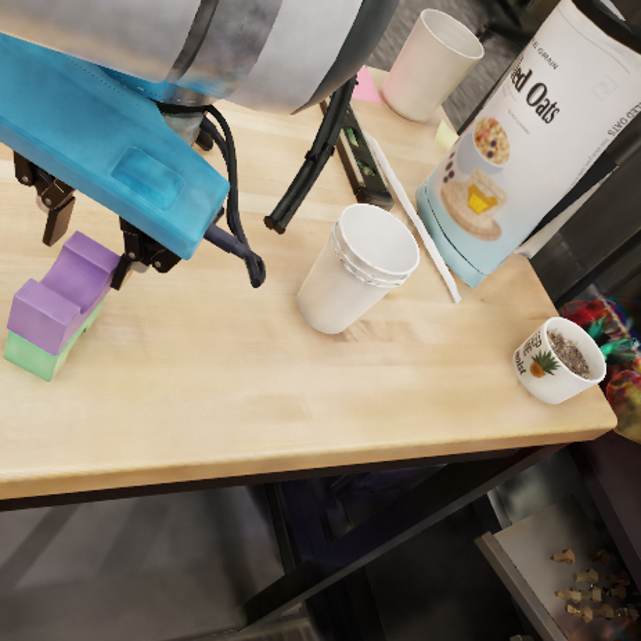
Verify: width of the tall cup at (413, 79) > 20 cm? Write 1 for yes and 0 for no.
0
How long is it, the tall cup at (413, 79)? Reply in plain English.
I'd say 14.7 cm.
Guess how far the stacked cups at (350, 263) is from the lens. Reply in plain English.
Somewhere near 54.3 cm.
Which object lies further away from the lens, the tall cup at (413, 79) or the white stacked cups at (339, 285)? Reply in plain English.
My answer is the tall cup.
